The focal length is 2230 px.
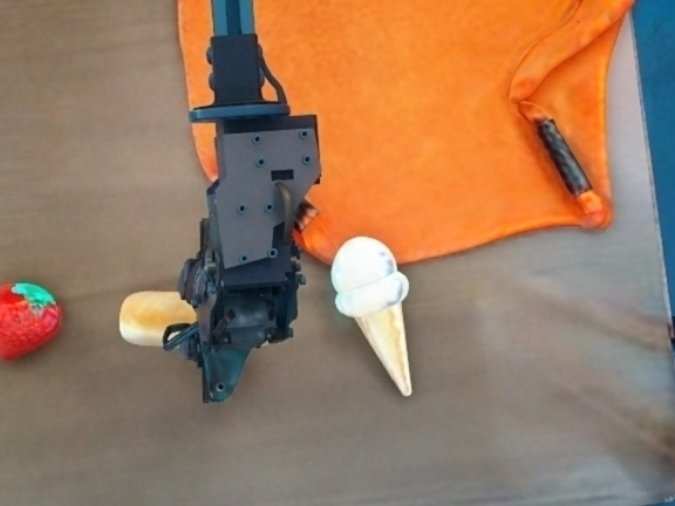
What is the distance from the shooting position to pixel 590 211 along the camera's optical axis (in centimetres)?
130.8

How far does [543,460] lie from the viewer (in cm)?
129.7

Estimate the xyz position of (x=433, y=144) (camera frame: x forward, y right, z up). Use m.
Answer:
(1.316, 0.056, 0.064)

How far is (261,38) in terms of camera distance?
1319 millimetres

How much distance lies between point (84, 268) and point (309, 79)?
0.568ft

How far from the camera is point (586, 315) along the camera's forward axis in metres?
1.31

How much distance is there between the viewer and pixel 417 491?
129.0 cm

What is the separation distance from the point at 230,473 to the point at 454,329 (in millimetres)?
155

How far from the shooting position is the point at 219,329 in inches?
43.72

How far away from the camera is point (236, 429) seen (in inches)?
50.73

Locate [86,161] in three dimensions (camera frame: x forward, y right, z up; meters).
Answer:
(1.306, -0.147, 0.054)

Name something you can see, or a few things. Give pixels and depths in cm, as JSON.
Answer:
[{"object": "white ice cream cone", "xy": [368, 293], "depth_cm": 126.4}, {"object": "red strawberry", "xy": [20, 312], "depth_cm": 125.1}]

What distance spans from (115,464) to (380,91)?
0.27 m

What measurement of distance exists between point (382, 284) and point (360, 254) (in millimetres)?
21

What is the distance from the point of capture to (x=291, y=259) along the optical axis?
1.08 metres
